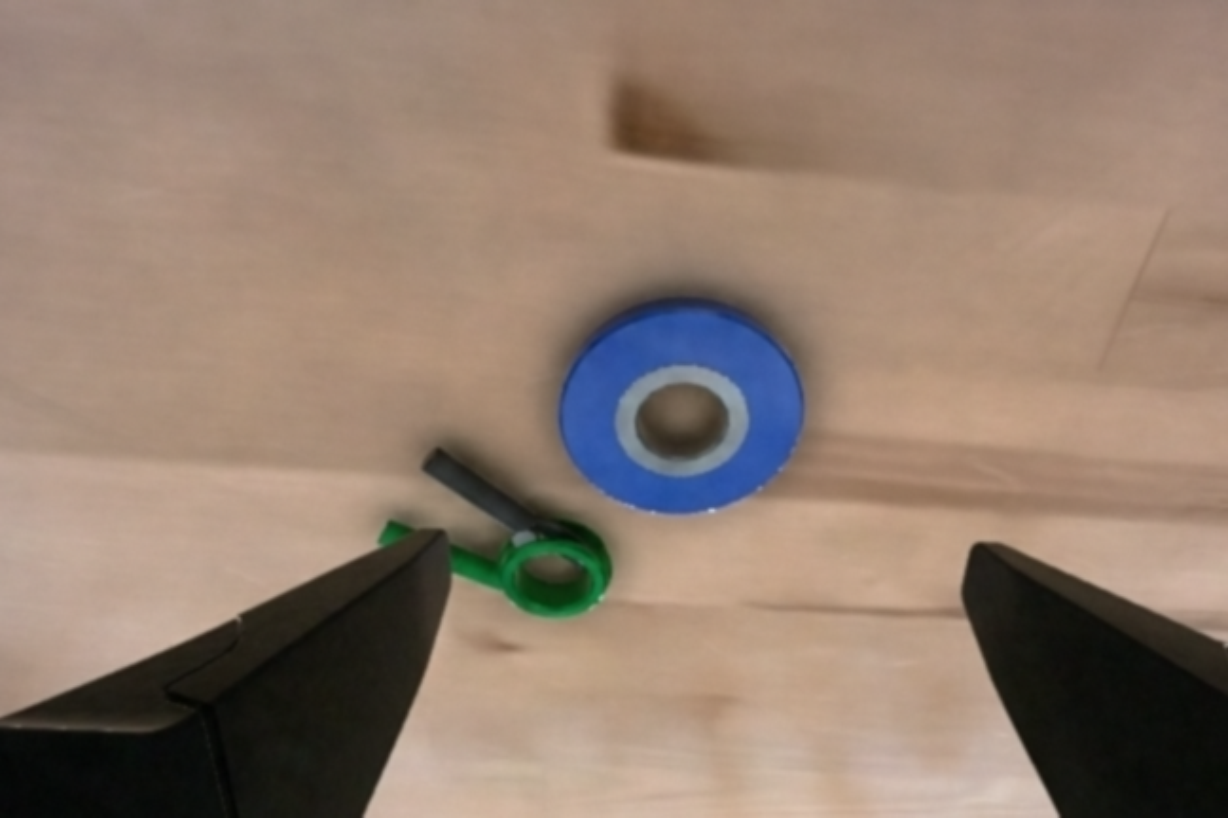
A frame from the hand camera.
Looking at the blue plate, how wide is it? (in centimetres) Use a full sentence.

A grasp on the blue plate requires a jaw opening of about 6.3 cm.

I'd like to know the distance between the blue plate @ (x=738, y=345) and the collar @ (x=569, y=548). (in centimetres) Use a full sentence.

In the real scene, the blue plate @ (x=738, y=345) and the collar @ (x=569, y=548) are separated by 7.7 cm, point to point.

Give the depth of the blue plate relative to the camera. (in centimetres) Use a full sentence.

As far as I can tell, the blue plate is 16.6 cm from the camera.

